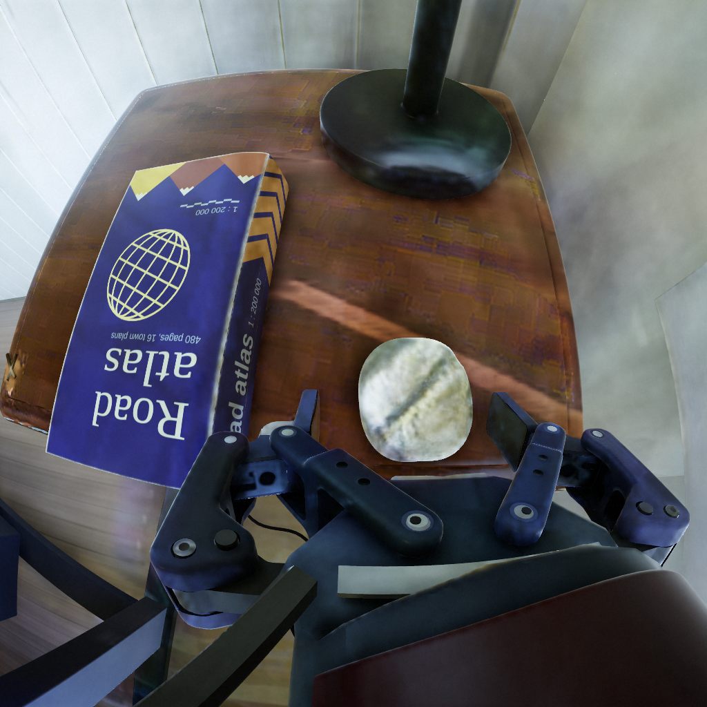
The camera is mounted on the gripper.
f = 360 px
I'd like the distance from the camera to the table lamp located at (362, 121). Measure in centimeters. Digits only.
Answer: 21.2
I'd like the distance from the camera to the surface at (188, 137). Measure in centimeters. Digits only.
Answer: 24.1
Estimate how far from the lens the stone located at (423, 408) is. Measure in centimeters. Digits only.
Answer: 15.1
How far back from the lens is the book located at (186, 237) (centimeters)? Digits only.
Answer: 17.2
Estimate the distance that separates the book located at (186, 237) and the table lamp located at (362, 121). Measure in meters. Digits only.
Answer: 0.145
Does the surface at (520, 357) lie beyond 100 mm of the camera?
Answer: yes
